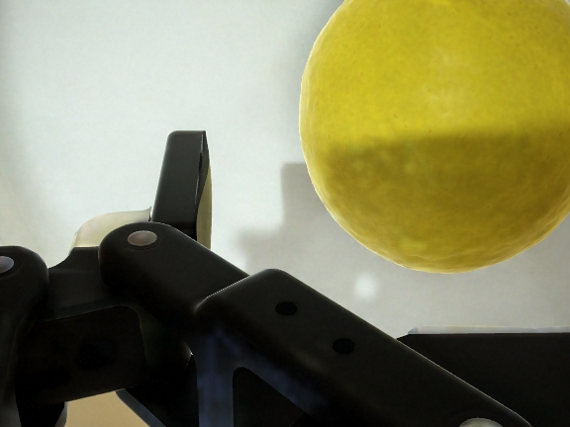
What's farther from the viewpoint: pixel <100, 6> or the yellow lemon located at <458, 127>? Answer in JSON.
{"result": "pixel <100, 6>"}
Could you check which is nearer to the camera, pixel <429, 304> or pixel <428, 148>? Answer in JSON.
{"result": "pixel <428, 148>"}
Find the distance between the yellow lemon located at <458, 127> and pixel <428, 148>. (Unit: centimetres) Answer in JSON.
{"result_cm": 0.7}
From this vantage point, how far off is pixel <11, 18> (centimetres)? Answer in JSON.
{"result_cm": 20.2}
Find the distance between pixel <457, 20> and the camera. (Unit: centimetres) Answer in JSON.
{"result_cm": 16.6}
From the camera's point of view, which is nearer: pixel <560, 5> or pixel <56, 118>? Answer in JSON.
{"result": "pixel <560, 5>"}
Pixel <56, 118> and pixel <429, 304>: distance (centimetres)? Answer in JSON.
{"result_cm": 13.2}
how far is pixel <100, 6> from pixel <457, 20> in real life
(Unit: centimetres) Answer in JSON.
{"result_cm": 8.7}
